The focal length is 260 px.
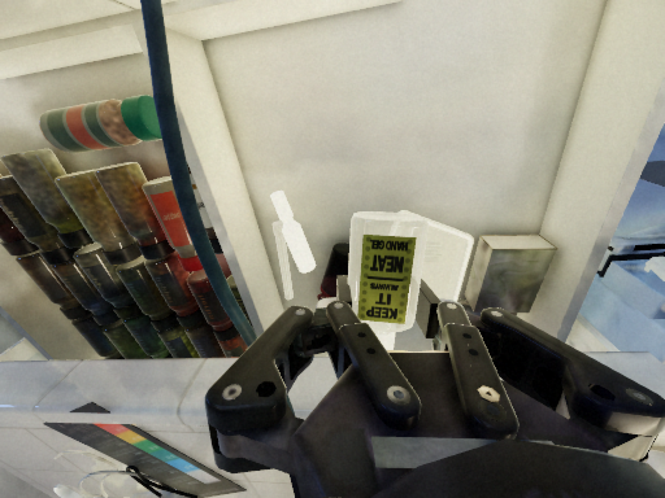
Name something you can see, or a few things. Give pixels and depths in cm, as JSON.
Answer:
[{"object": "black card", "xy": [144, 458], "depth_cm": 29.0}, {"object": "clear bottle", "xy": [378, 270], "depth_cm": 14.2}]

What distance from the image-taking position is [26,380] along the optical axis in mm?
286

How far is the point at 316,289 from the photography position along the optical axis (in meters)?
0.379

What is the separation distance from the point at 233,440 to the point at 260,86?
11.26 inches

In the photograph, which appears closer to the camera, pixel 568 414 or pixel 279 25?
pixel 568 414

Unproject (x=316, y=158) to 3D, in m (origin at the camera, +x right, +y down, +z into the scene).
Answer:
(-0.018, -0.100, 0.286)

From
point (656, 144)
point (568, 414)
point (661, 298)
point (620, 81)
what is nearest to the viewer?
point (568, 414)

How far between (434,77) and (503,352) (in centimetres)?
24.0

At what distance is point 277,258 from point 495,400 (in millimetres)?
313

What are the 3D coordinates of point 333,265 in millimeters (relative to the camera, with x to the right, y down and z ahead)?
(1, 20, 313)

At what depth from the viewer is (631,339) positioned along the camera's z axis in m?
0.259

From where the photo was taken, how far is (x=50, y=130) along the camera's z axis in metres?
0.249

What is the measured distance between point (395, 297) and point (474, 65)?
0.232 m

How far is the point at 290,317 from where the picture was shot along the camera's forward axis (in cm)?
11.6

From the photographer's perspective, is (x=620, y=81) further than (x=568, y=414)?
Yes

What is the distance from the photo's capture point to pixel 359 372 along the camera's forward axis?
3.31 inches

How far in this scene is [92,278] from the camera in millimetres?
342

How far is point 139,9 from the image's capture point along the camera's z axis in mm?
176
